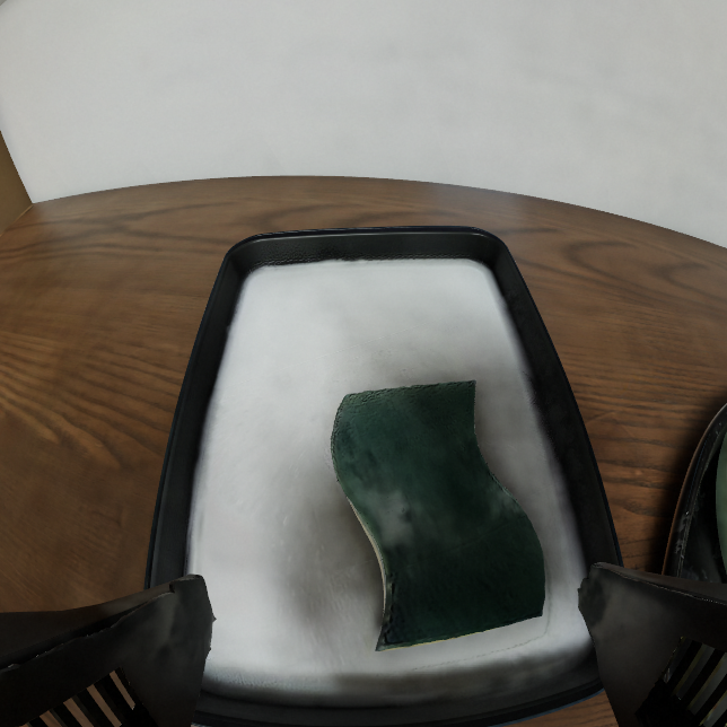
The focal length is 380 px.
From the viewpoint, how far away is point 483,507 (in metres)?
0.139

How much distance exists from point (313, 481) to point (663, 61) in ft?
1.501

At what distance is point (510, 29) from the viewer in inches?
8.79

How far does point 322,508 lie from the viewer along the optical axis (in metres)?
0.156

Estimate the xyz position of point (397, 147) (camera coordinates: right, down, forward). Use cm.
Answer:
(3.5, -22.2, 34.4)

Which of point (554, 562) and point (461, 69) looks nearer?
point (554, 562)

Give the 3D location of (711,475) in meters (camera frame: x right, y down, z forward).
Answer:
(0.219, 0.075, 0.160)

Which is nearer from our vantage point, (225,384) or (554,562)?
(554,562)

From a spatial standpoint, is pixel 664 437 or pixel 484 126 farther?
pixel 484 126

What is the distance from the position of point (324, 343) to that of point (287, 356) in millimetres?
22

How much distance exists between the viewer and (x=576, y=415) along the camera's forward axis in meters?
0.153

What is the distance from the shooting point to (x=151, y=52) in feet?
0.876

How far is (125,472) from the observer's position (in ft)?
0.600

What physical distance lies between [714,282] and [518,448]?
0.344 meters

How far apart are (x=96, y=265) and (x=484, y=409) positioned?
36.9cm

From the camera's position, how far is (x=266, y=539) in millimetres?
148

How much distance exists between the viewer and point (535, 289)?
26.5 cm
